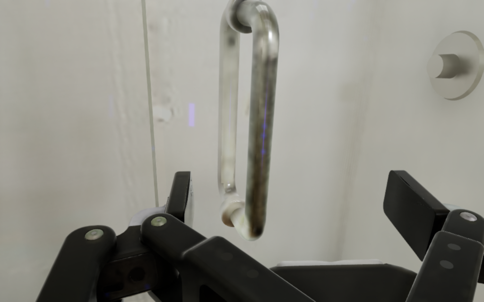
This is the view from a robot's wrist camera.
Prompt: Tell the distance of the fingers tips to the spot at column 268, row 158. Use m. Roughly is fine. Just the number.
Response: 0.14

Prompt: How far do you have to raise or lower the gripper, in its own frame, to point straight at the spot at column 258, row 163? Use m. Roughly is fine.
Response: down: 0.05

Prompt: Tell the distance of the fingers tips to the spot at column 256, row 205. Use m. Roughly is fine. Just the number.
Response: 0.15

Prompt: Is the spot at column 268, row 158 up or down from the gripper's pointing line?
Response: down

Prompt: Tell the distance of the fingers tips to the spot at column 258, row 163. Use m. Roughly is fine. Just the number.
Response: 0.13

